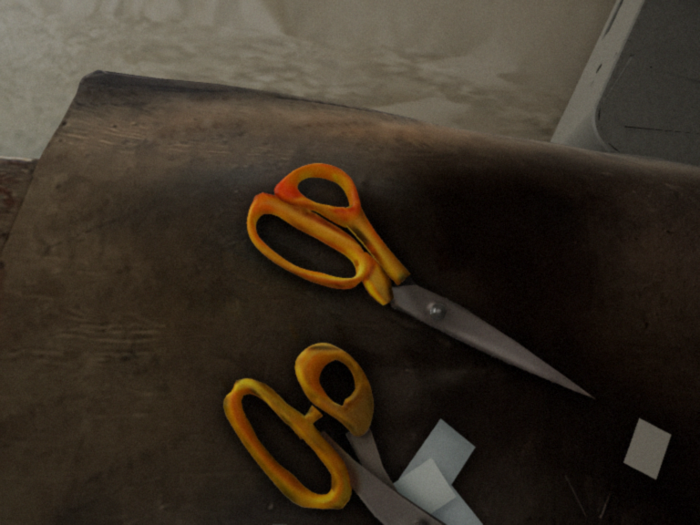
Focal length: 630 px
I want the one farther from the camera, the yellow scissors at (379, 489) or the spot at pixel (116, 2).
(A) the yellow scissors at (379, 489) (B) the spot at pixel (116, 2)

B

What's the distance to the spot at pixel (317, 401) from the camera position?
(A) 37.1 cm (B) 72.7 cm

A

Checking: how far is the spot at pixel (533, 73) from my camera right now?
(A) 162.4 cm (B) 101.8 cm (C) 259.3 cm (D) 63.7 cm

B

